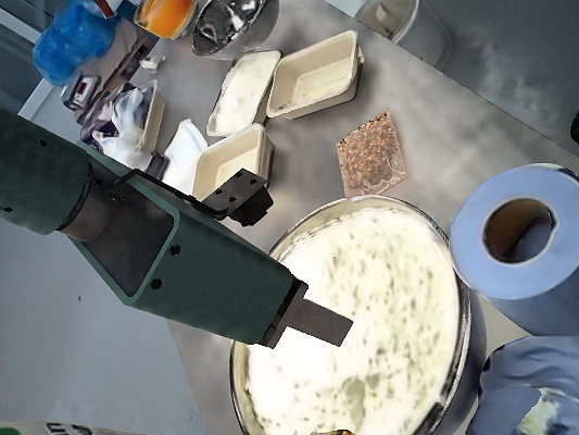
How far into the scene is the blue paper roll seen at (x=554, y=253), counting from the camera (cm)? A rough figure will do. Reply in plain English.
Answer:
Around 49 centimeters.
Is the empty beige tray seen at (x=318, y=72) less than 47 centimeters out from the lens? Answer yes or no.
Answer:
no
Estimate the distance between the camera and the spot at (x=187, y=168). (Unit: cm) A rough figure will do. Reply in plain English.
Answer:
127 centimeters, roughly.
